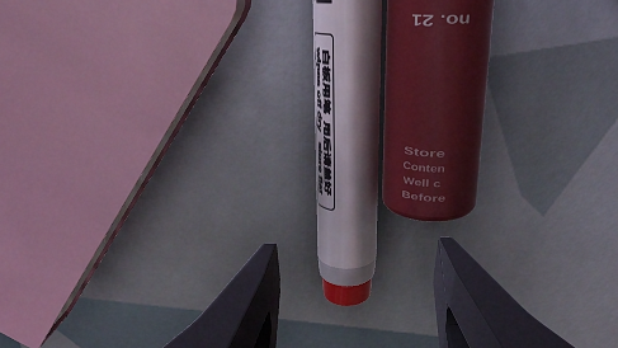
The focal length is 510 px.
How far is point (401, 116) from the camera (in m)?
0.109
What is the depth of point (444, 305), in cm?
10.3
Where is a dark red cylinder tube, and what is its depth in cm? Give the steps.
Position in the image: (440, 116)
Edges: (386, 59), (488, 63)
Span in the image = √((488 - 386)² + (63 - 59)²) = 102 px
Real span ≈ 2.2 cm
Distance from the camera = focal length × real span / span in the image = 510 × 2.2 / 102 = 11.0 cm
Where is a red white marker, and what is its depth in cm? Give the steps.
Position in the image: (348, 144)
Edges: (315, 104), (379, 104)
Span in the image = 379 - 315 = 64 px
Real span ≈ 1.5 cm
Distance from the camera = focal length × real span / span in the image = 510 × 1.5 / 64 = 12.0 cm
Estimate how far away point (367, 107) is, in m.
0.113
